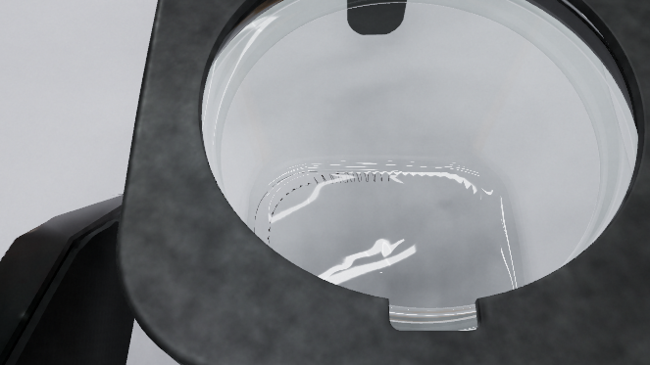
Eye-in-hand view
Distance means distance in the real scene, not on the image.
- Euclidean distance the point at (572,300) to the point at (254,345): 3.5 cm
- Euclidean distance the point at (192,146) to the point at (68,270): 2.1 cm
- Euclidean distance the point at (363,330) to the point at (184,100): 3.8 cm
